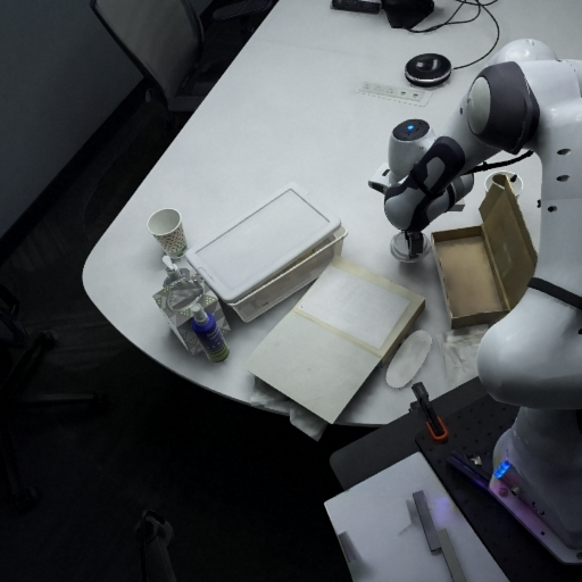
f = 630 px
how far away is the paper cup near [161, 227] from the camera in this shot
In m, please.
1.62 metres
Seen from the camera, which is farther off, the book near [290, 354] or pixel [560, 296]?
The book near [290, 354]
Measure how far the white container lid near [291, 209] and the brown cardboard box near [498, 269] are from each other. In m, please.
0.50 metres
